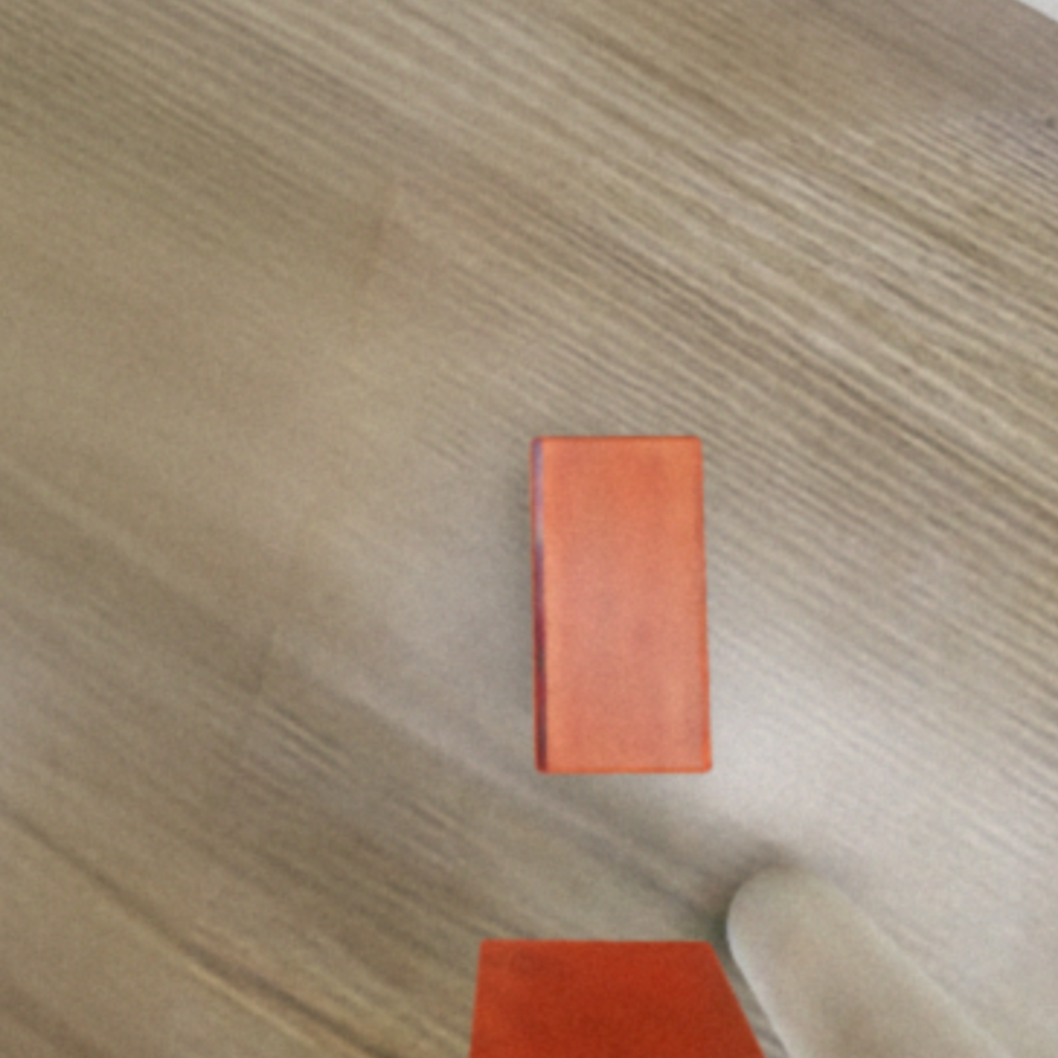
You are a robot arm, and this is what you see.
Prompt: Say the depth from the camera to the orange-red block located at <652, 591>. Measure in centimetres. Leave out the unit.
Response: 16.6

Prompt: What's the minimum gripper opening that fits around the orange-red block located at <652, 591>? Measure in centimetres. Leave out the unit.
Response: 3.1

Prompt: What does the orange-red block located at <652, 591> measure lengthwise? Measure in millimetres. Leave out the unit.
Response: 59

